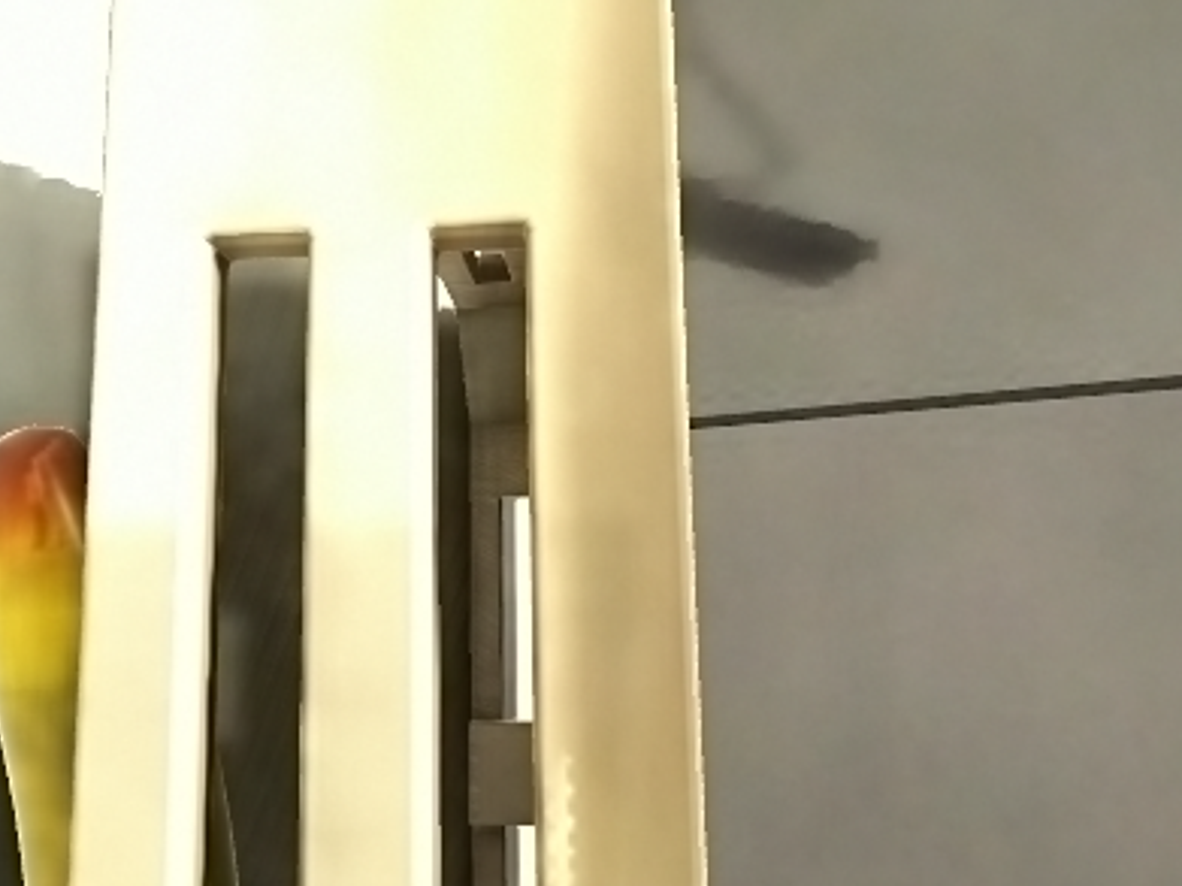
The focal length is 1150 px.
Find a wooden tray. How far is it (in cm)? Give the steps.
Position in the image: (497, 77)
Edges: (88, 482), (688, 482)
Size in the image = 688 - 88 = 600 px
Real size ≈ 5.2 cm
Distance = focal length * real size / size in the image = 1150 * 5.2 / 600 = 10.0 cm
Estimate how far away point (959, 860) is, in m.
0.906
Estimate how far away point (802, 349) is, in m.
1.050
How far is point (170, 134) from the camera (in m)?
0.106
